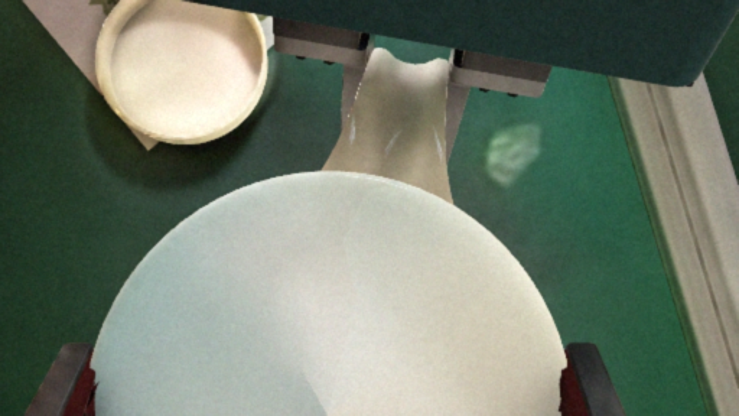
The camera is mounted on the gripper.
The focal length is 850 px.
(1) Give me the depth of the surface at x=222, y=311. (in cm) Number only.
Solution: 14
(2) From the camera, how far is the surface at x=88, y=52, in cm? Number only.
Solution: 42
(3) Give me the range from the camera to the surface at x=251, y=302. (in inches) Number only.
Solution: 6
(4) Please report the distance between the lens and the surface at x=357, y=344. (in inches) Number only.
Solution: 6
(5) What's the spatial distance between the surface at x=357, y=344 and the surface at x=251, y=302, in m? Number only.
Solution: 0.02
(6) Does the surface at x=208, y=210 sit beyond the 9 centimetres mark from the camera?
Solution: yep
